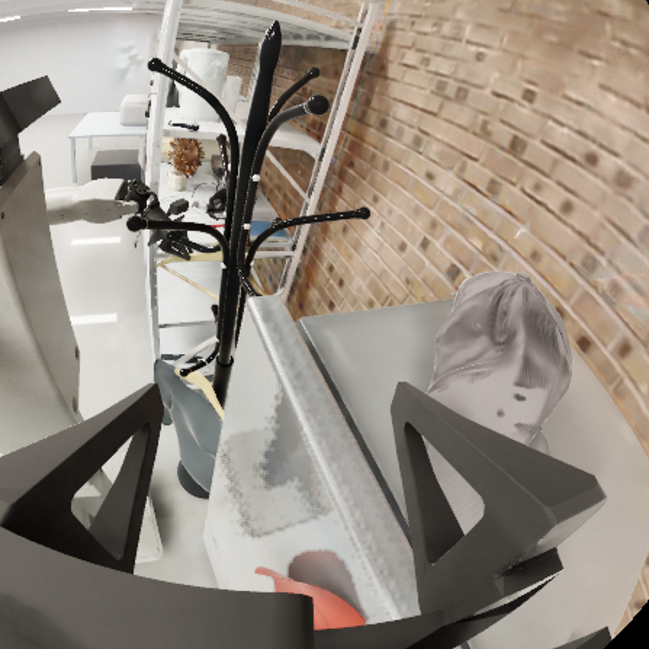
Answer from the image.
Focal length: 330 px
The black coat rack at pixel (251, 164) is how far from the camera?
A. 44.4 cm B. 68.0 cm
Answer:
A.
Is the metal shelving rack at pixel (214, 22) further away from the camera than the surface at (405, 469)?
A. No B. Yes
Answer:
B.
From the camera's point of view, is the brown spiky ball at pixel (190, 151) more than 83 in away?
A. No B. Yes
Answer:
A.
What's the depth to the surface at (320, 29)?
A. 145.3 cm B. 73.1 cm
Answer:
B.
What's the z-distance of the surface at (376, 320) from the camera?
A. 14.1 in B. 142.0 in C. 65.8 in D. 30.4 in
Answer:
A.
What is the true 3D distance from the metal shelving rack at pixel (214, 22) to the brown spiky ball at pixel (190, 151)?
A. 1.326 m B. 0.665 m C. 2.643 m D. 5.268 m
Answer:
B.
